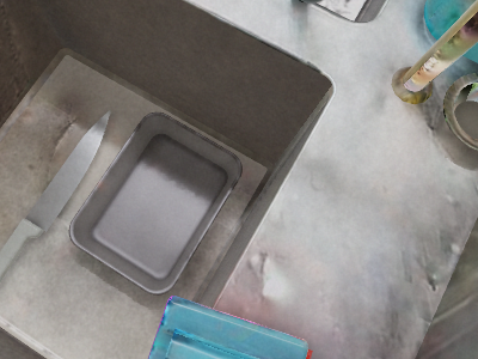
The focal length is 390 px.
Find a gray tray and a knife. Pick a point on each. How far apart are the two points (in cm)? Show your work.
Gray tray: at (192, 178), depth ≈ 65.1 cm
Knife: at (42, 219), depth ≈ 62.6 cm
Offset in the image plane ≈ 25.1 cm
Depth offset = 65.1 − 62.6 = 2.5 cm
Total distance = √(offset in the image plane² + depth offset²) = √(25.1² + 2.5²) = 25.2 cm
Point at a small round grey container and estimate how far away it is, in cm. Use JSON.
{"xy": [475, 114], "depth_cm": 35.8}
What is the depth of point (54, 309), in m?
0.606
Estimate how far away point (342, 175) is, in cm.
34.9
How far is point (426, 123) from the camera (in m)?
0.360
